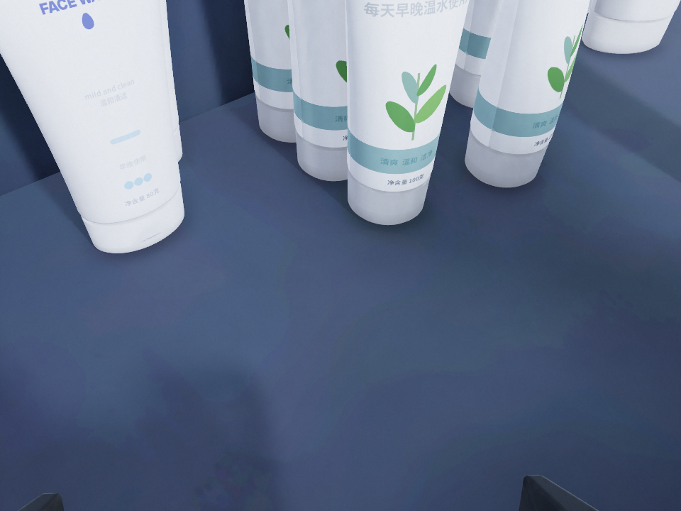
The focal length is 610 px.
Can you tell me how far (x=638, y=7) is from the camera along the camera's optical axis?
37.4 centimetres

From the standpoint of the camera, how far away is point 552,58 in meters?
0.25

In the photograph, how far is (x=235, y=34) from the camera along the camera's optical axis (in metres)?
0.32

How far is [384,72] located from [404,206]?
0.217 feet

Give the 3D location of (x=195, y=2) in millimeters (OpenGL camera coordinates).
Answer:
(-71, 125, -297)

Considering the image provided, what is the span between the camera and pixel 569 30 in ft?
0.81

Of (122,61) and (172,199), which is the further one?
(172,199)

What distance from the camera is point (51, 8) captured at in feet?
0.62

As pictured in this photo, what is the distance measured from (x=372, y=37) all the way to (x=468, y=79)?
0.14 m

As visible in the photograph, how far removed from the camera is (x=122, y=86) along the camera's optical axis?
214mm

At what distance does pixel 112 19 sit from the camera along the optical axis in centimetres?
20.3

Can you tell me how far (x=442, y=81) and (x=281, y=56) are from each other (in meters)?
0.09

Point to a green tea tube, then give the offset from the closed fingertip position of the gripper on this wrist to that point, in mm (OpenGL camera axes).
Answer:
(535, 33), offset (84, 131, -136)

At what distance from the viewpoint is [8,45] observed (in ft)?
0.62

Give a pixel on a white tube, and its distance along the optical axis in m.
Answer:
(50, 45), 0.195 m

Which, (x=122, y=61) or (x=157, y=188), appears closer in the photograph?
(x=122, y=61)

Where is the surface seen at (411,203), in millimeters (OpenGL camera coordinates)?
(31, 23, -270)

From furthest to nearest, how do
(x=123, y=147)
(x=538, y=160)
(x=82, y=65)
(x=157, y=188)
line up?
(x=538, y=160) > (x=157, y=188) > (x=123, y=147) > (x=82, y=65)

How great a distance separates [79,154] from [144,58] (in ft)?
0.14
